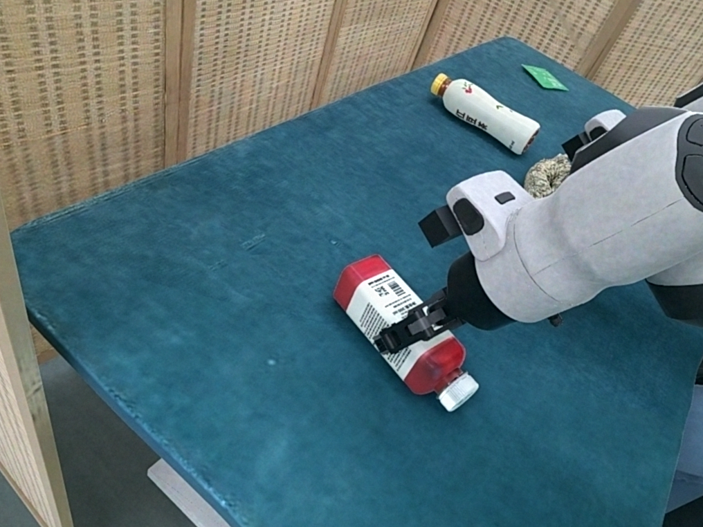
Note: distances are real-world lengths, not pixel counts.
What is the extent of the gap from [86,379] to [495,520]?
0.40 meters

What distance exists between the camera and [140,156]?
101.6cm

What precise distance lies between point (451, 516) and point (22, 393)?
0.40 meters

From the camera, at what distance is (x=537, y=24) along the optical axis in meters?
1.54

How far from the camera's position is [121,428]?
1.18m

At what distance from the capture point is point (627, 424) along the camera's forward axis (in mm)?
616

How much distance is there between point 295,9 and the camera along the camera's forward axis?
1129 mm

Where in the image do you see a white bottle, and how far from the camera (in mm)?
(513,131), 961 mm

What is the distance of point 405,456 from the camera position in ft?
1.66

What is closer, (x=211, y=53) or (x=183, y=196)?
(x=183, y=196)

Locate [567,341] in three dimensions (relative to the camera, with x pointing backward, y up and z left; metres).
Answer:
(-0.683, -0.103, -0.282)

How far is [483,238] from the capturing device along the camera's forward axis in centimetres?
41.5

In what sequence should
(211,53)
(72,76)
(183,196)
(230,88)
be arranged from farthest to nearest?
(230,88) → (211,53) → (72,76) → (183,196)

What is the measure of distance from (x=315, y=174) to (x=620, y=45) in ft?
3.93

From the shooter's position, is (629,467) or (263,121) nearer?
(629,467)

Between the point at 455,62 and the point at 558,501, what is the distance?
98.6 centimetres

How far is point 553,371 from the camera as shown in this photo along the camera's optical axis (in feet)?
2.10

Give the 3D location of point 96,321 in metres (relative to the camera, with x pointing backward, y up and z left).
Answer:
(-0.511, -0.057, 0.247)
